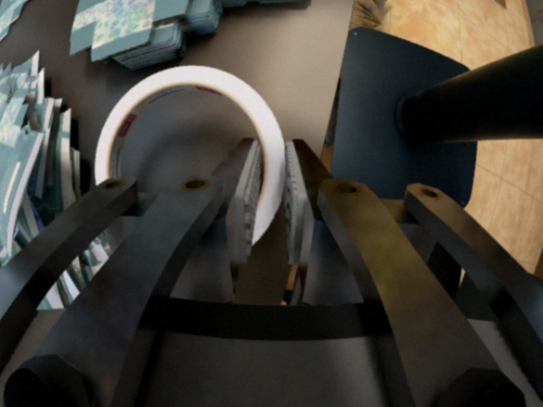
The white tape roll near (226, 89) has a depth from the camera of 0.097m.
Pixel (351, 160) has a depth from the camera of 0.649m.
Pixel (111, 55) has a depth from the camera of 0.113m.
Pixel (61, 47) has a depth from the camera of 0.135m.
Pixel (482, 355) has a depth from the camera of 0.014m.
